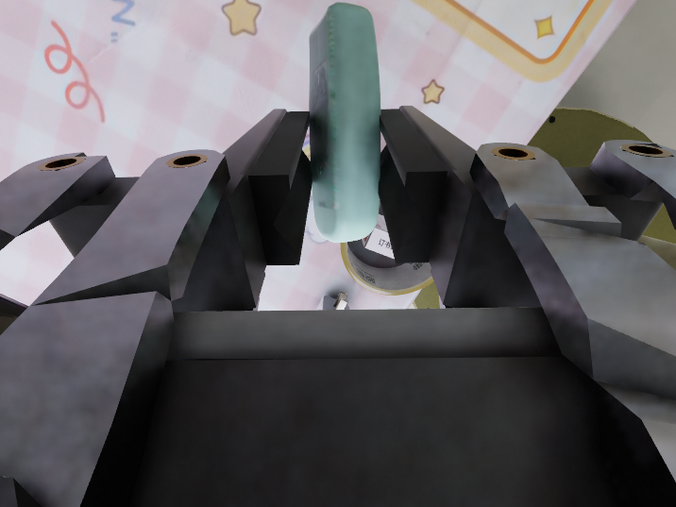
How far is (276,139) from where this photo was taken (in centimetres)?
7.4

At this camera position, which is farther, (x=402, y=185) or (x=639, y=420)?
(x=402, y=185)

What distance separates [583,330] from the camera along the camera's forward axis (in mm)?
21

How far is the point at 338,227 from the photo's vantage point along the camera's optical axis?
0.096m

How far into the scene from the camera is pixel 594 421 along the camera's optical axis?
0.77 inches

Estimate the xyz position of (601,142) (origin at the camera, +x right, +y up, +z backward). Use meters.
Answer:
(0.506, 0.215, -0.581)

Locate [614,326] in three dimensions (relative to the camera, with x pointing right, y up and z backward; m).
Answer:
(0.018, -0.005, -0.020)

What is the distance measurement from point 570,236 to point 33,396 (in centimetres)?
4.2

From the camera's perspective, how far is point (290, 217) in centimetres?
7.1

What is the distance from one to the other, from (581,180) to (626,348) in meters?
0.040

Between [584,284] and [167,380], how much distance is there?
0.104 ft

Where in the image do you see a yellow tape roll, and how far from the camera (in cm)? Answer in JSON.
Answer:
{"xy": [398, 285], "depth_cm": 22.5}

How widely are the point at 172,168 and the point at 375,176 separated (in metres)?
0.063

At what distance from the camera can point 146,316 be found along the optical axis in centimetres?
2.1

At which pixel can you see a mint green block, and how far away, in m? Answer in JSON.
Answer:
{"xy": [346, 114], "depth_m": 0.086}

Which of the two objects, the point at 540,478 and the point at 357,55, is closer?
the point at 540,478

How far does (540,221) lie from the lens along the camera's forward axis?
0.030 meters

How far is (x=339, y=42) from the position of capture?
0.081m

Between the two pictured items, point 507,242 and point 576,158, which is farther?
point 576,158
